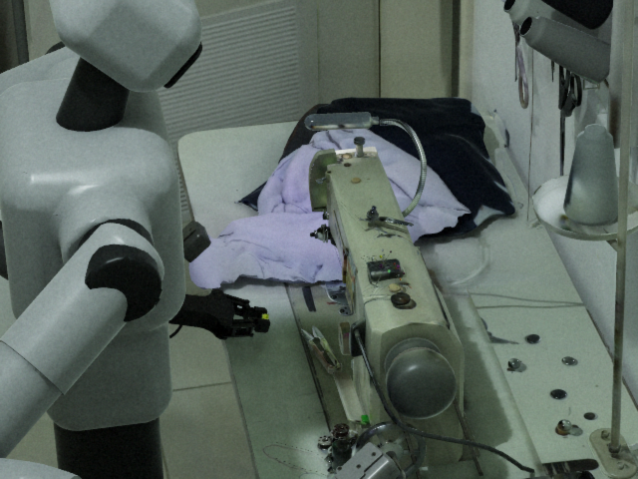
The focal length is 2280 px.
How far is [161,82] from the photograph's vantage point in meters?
2.509

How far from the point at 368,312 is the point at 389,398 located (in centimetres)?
11.9

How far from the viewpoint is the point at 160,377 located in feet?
8.807

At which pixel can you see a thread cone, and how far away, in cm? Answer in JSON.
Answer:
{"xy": [591, 159], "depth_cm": 278.4}

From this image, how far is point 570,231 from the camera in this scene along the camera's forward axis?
281.7cm

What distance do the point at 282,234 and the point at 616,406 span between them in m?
0.638

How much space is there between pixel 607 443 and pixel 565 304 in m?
0.333

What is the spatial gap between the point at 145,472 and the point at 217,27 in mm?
1723

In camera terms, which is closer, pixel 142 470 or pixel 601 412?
pixel 142 470

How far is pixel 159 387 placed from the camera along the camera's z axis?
2.690 m

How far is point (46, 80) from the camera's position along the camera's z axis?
2660 mm

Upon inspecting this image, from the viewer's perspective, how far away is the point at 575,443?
2951 mm

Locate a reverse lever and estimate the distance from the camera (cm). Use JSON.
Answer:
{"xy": [355, 410], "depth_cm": 288.3}

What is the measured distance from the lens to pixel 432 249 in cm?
335.1

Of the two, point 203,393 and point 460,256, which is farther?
point 203,393

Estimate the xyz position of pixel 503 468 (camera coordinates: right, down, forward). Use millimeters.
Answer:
(236, 292, 2910)

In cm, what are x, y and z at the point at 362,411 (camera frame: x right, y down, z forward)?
(5.5, 21.8, 288.8)

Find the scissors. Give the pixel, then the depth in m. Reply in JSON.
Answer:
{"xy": [569, 102], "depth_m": 3.079}

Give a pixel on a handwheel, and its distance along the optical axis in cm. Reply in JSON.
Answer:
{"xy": [429, 378], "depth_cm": 275.1}

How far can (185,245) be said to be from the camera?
3.034m

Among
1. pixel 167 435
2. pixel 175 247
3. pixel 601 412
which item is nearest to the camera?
pixel 175 247

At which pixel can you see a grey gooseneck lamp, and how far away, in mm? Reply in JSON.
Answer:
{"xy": [356, 118], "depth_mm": 3119}
